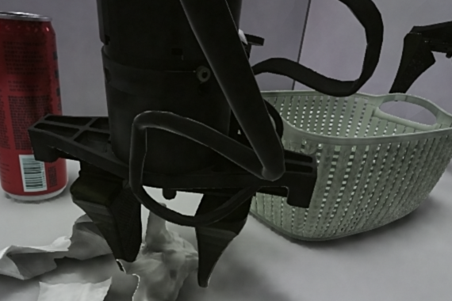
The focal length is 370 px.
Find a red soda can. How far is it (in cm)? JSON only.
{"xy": [29, 46], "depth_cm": 27.2}
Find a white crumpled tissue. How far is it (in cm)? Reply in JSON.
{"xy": [168, 262], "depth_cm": 24.3}
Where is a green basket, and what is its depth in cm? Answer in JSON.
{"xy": [424, 160], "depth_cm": 30.5}
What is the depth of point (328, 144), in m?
0.25
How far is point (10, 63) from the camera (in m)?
0.27
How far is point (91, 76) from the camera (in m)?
0.48
